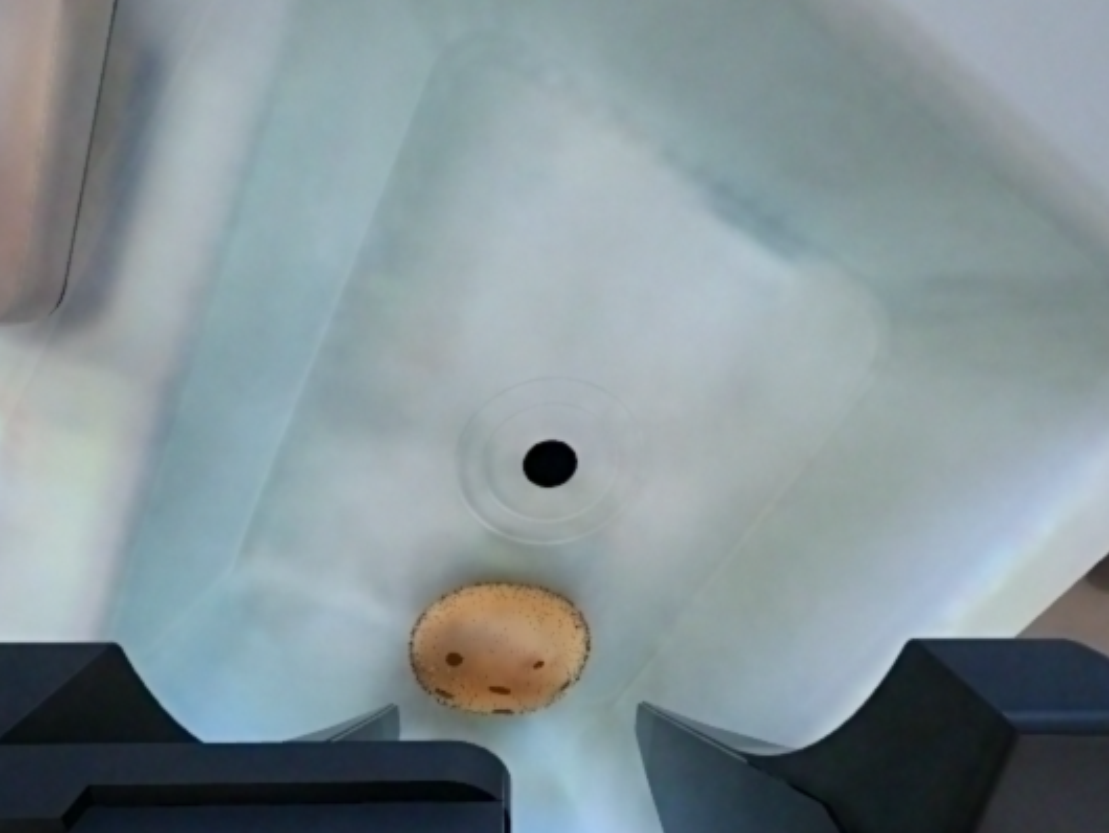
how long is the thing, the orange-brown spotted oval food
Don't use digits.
Fifty-nine millimetres.

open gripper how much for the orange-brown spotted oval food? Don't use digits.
Forty-two millimetres.

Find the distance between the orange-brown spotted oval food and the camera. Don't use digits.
One hundred thirty-six millimetres.

